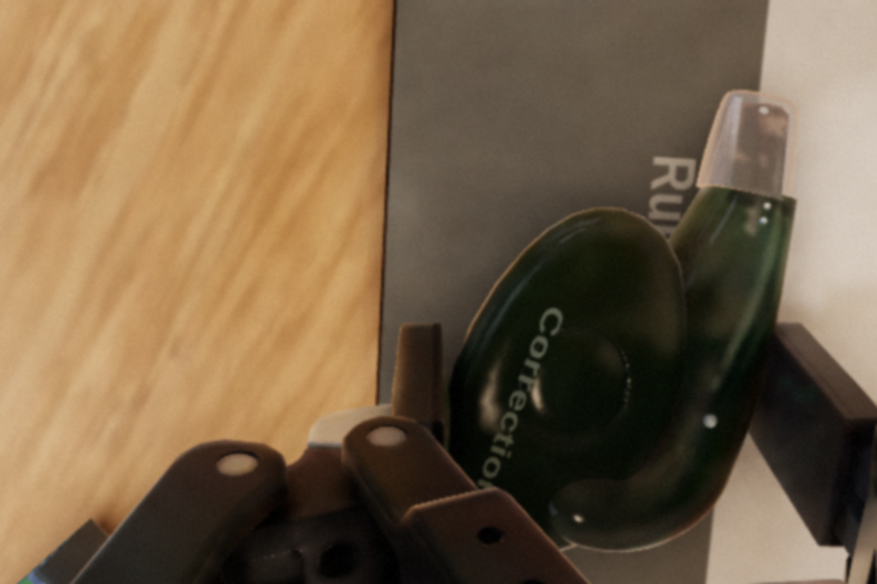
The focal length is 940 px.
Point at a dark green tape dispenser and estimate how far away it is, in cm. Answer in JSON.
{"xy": [662, 349], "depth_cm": 15.3}
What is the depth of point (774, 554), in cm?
19.8
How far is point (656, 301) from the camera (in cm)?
15.2
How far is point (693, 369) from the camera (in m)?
0.156
